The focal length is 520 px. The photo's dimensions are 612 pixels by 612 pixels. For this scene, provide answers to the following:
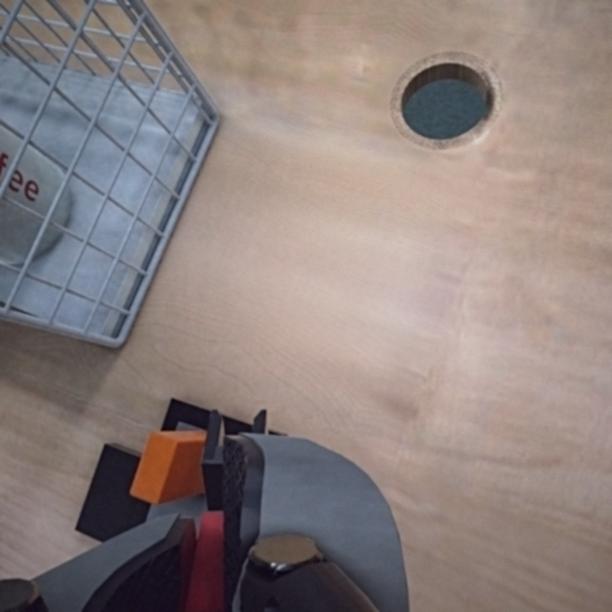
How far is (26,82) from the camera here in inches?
13.58

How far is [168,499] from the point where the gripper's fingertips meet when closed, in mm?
116

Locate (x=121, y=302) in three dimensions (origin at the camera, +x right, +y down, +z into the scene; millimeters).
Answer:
(-104, -2, 295)

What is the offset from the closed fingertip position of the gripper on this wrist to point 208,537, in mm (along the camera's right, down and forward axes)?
(-2, -3, -3)

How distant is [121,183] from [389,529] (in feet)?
0.944

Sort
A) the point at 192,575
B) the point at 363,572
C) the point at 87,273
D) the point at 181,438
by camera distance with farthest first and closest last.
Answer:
the point at 87,273 → the point at 181,438 → the point at 192,575 → the point at 363,572

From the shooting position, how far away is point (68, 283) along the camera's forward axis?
0.246m

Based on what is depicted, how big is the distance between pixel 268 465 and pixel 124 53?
225 mm

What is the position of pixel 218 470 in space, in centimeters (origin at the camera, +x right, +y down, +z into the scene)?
(-2.1, 4.0, 12.6)

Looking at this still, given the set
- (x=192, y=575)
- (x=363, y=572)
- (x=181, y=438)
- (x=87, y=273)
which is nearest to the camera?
(x=363, y=572)

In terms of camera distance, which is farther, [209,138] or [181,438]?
[209,138]

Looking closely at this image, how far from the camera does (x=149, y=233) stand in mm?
298

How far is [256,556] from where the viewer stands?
0.178ft

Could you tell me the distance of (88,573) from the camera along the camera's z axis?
3.02 inches

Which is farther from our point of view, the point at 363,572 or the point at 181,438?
the point at 181,438

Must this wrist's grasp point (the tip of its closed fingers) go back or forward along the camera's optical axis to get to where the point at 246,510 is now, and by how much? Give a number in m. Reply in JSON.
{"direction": "back", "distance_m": 0.042}

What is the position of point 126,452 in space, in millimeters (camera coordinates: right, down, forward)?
(-94, 77, 274)

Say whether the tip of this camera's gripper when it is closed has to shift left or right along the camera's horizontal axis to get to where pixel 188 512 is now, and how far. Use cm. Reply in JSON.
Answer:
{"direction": "left", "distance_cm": 3.9}

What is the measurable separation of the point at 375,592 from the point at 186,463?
6.73 inches

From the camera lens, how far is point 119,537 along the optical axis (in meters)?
0.088

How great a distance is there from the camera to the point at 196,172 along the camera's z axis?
12.26 inches

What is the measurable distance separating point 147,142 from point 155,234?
56mm

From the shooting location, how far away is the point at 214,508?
0.134 metres

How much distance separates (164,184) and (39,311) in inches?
4.10

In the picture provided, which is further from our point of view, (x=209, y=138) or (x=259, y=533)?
(x=209, y=138)

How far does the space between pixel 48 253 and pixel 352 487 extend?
0.294m

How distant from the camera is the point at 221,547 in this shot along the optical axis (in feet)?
0.336
